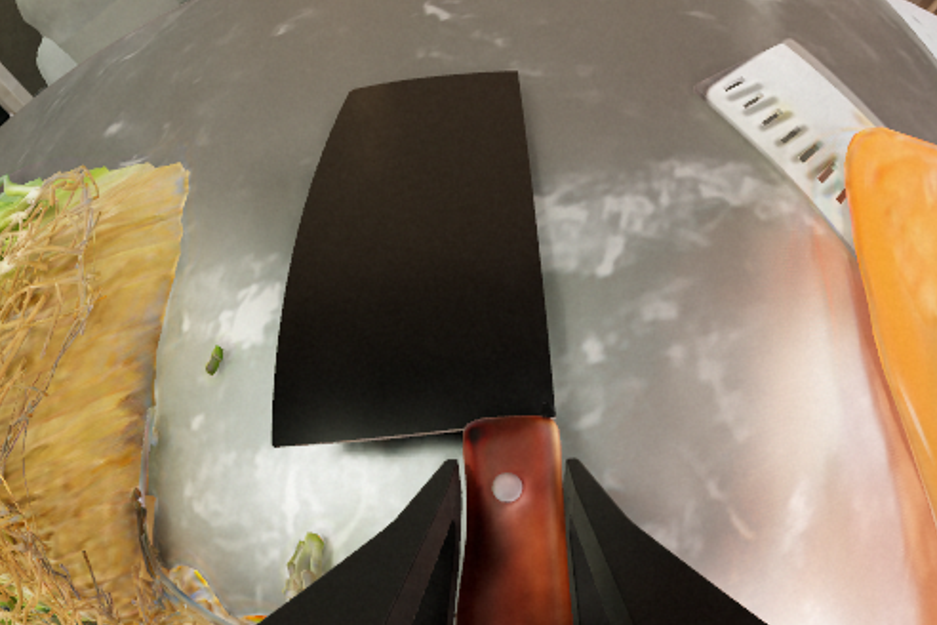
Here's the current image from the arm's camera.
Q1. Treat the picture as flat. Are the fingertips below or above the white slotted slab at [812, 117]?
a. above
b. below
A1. b.

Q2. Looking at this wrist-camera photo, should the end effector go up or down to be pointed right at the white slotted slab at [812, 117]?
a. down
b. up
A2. b.

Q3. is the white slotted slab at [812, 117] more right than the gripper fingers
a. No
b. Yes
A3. b.

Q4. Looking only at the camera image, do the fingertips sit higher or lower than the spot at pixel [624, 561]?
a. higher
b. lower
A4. a.

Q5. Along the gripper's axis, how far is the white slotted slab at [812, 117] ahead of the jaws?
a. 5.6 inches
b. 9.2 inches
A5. a.

